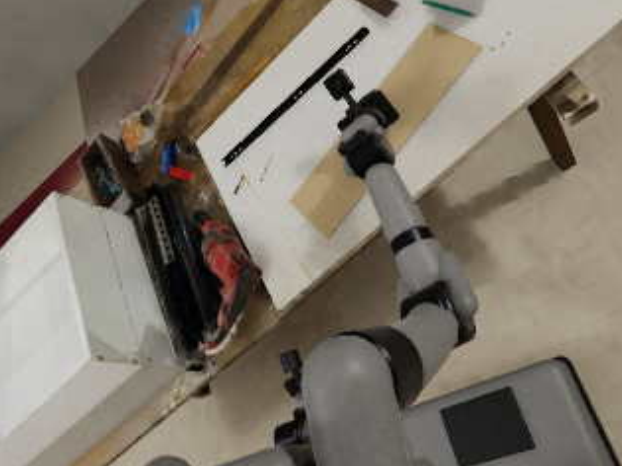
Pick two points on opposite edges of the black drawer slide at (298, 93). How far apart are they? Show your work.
Actual span ≈ 43.9 cm
Endpoints: (225, 162), (367, 29)
Span in pixels = √((367 − 225)² + (162 − 29)²) = 195 px
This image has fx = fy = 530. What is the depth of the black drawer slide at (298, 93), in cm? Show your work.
Depth = focal length × actual span / span in pixels = 530 × 43.9 / 195 = 119.3 cm
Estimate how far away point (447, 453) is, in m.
1.369
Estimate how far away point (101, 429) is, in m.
1.217
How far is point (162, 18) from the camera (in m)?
2.009
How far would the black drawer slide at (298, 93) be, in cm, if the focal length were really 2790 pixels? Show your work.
Depth = focal length × actual span / span in pixels = 2790 × 43.9 / 195 = 628.1 cm
